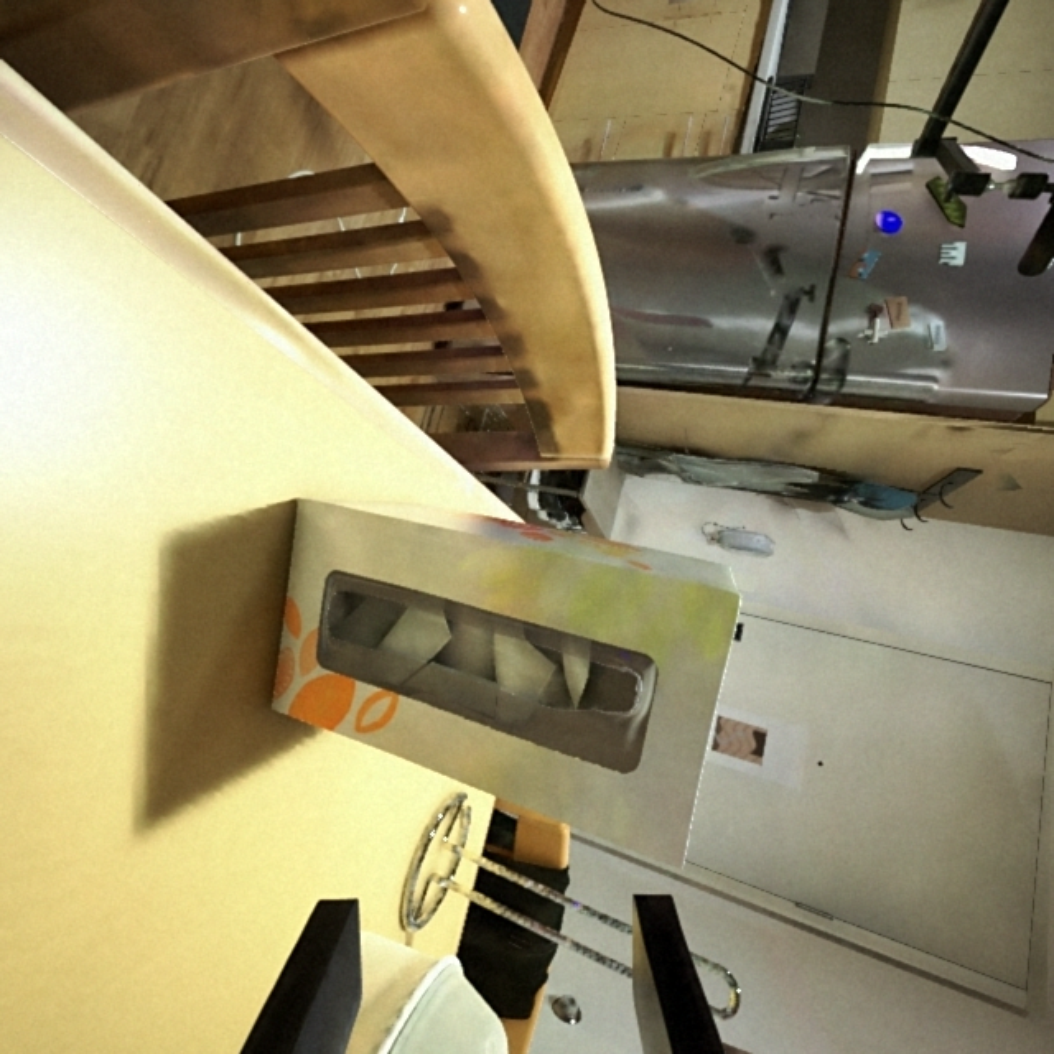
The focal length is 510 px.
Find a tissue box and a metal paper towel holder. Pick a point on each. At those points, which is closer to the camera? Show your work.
Tissue box: pixel (417, 593), depth ~ 25.3 cm
Metal paper towel holder: pixel (544, 931), depth ~ 50.3 cm
Comparison: 25.3 < 50.3
Closer to the camera: tissue box
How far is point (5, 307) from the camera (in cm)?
15.4
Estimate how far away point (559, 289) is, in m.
0.344
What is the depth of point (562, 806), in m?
0.231
